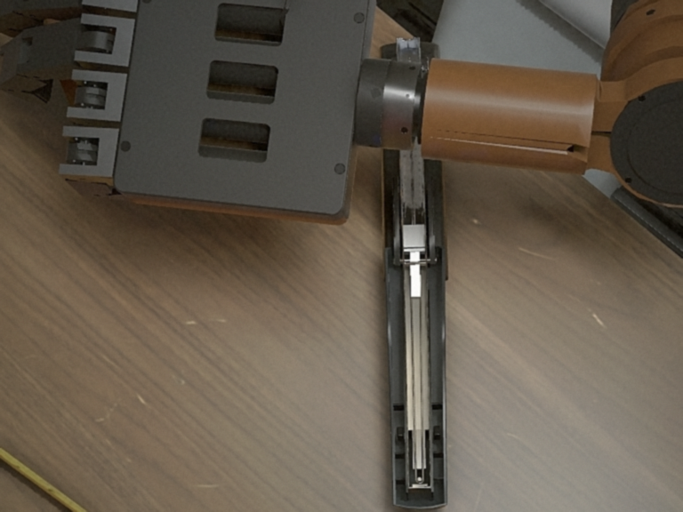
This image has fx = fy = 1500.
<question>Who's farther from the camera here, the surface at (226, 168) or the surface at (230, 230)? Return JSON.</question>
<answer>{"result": "surface at (230, 230)"}</answer>
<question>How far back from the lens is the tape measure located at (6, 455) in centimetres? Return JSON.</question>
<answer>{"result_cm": 85.3}</answer>
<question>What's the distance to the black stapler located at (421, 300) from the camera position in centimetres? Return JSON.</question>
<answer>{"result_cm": 85.4}</answer>
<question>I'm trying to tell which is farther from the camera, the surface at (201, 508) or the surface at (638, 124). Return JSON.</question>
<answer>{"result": "surface at (201, 508)"}</answer>
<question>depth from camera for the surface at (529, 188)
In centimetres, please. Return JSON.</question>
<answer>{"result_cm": 89.5}</answer>
